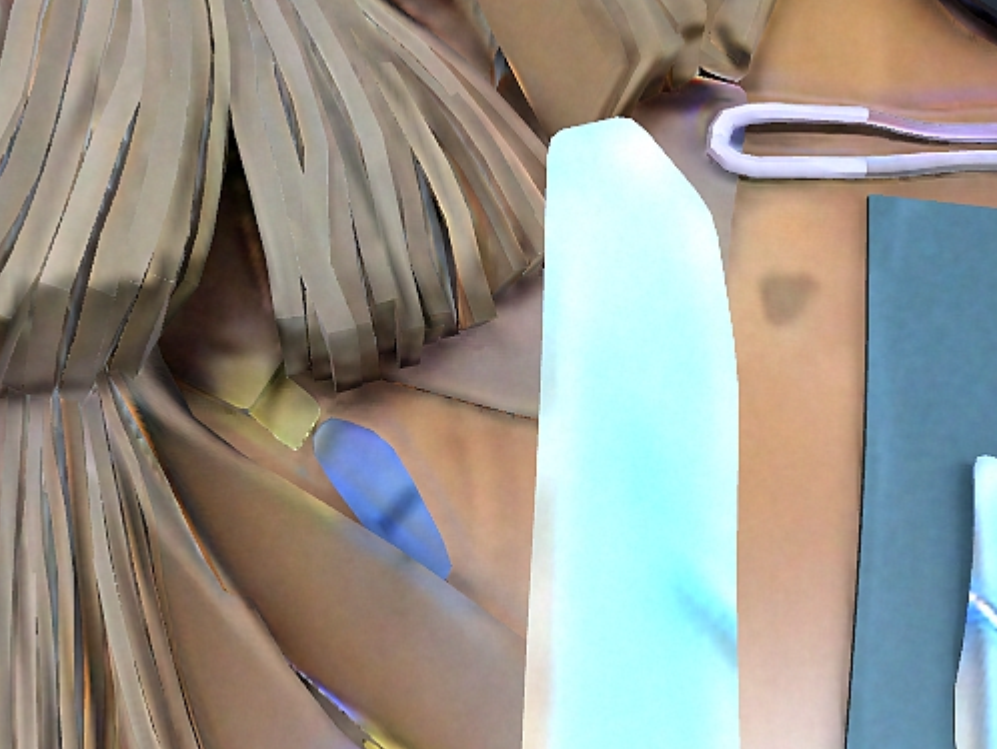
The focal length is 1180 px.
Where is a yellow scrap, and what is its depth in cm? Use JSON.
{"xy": [299, 409], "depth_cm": 27.1}
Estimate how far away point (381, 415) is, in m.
0.28
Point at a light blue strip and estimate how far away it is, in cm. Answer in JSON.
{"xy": [601, 563], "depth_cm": 15.7}
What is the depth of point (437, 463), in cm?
27.1
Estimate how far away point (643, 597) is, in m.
0.15
